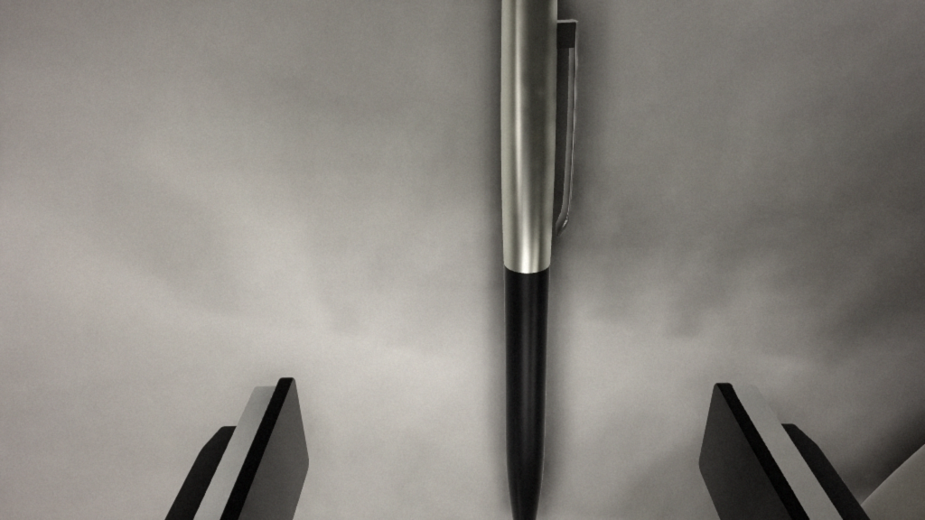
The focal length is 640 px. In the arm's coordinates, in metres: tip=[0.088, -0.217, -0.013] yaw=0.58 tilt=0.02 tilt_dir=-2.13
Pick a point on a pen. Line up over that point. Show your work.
Pen: at (524, 355)
Going straight down, the gripper lands at: (503, 351)
Offset right in the picture: about 0.003 m
Offset up in the picture: about 0.005 m
Picture right, in the arm's axes = (cos(yaw), sin(yaw)) = (cos(0.58), sin(0.58)) = (0.836, 0.548)
Picture up, in the arm's axes = (-sin(yaw), cos(yaw)) = (-0.548, 0.836)
Move = offset right * picture right + offset up * picture up = 0.003 * (0.836, 0.548) + 0.005 * (-0.548, 0.836) = (0.000, 0.006) m
New position = tip + move = (0.088, -0.217) + (0.000, 0.006) = (0.088, -0.211) m
Length of the move = sqrt(0.000^2 + 0.006^2) = 0.006 m
Lined up already (within 0.02 m)? 0.006 < 0.02, so yes
